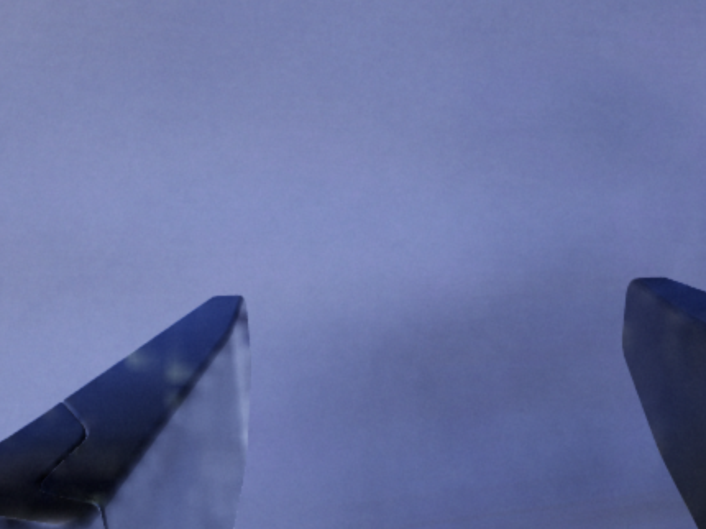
[request] Is pixel column 142, row 158 nearer than 0.13 m to the camera or not? Answer yes or no.
[reply] No.
[request] What depth would a depth sensor at the camera report for pixel column 320, row 174?
[reply] 0.323 m.
[request] Which one is closer up, pixel column 629, row 340 or pixel column 460, row 321?
[reply] Pixel column 629, row 340.
[request] Using depth, how far is pixel column 460, row 321 from pixel column 320, row 174?
[reply] 0.076 m.
[request] Please report the distance between the lens and pixel column 13, row 225.
[reply] 0.316 m.
[request] Given 0.5 m, is pixel column 398, row 299 nearer the camera than that? Answer yes or no.
[reply] Yes.
